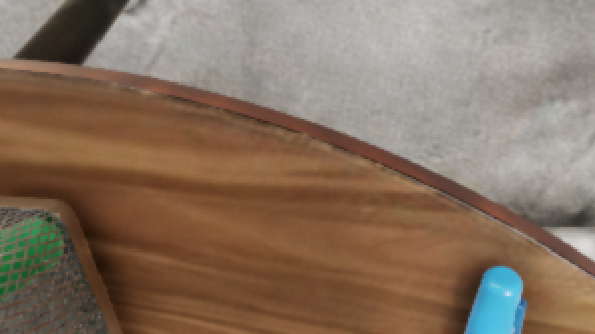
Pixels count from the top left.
estimated 3D distance, the mesh pen holder at pixel (7, 322) to the spot at pixel (268, 17) - 0.49 m
camera-to-mesh pen holder at pixel (7, 322) distance - 0.24 m
the spot at pixel (421, 276) depth value - 0.19 m
nearer to lens (the spot at pixel (346, 182) / the spot at pixel (362, 332)) - the spot at pixel (346, 182)
farthest of the spot at pixel (81, 174) and the spot at pixel (268, 17) - the spot at pixel (268, 17)
estimated depth of the spot at pixel (421, 190) - 0.17 m
the spot at pixel (113, 254) range from camera - 0.22 m
d(the spot at pixel (421, 276), the spot at pixel (81, 174)) - 0.10 m
